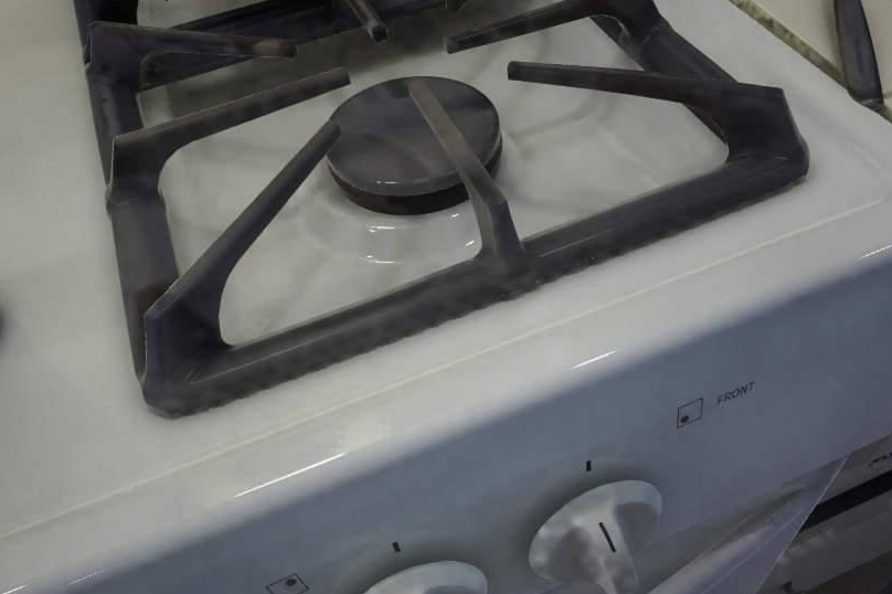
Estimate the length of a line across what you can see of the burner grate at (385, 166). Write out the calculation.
Physical span: about 26.2 cm
Endpoints: (110, 222), (779, 88)
Span in pixels = sqrt((779 - 110)^2 + (222 - 88)^2) = 682 px
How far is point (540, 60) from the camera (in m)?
0.38
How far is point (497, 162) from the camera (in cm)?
31.5
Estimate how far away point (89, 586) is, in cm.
19.8
